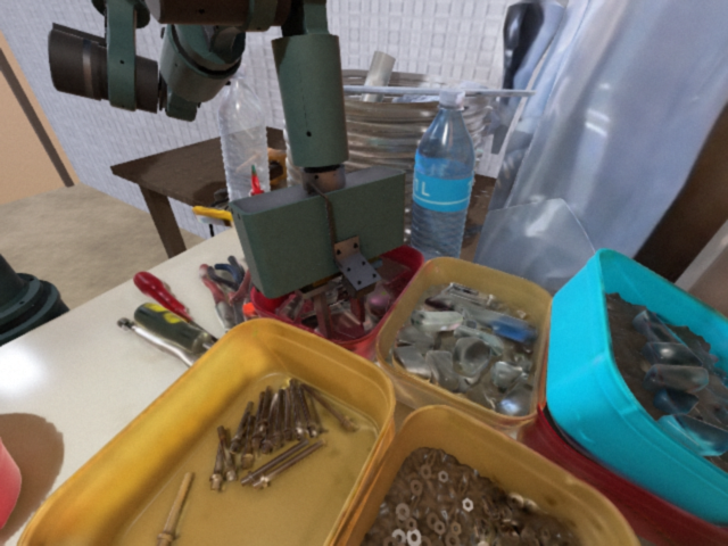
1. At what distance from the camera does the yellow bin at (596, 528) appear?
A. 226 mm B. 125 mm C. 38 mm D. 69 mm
A
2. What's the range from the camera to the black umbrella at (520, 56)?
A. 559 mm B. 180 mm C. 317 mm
A
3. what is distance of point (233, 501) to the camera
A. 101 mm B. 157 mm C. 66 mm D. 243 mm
D
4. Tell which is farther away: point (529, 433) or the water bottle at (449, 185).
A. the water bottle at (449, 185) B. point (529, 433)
A
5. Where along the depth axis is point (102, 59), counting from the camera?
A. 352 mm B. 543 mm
A
